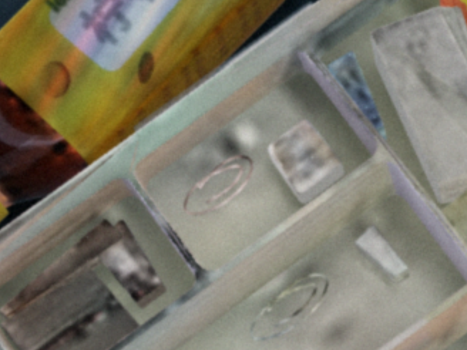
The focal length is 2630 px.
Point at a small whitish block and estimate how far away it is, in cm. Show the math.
Location: (311, 164)
Edges: (283, 177), (328, 143)
Apparent size = √((328 - 283)² + (177 - 143)²) = 56 px
Physical size ≈ 1.6 cm
Depth = focal length × physical size / apparent size = 2630 × 1.6 / 56 = 75.1 cm
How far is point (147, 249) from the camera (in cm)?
77.3
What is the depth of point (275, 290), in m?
0.770
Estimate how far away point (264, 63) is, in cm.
76.7
